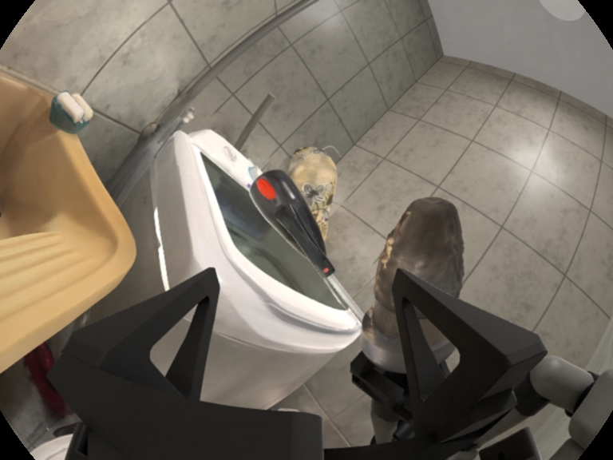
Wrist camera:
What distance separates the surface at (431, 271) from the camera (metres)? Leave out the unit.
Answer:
0.159
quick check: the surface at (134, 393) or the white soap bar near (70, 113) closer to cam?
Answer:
surface at (134, 393)
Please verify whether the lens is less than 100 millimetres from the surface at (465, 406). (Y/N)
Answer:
Y
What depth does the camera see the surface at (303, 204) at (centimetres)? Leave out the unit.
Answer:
56.4
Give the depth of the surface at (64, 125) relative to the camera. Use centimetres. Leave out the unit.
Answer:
24.0
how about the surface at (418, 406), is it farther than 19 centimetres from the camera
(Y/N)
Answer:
N
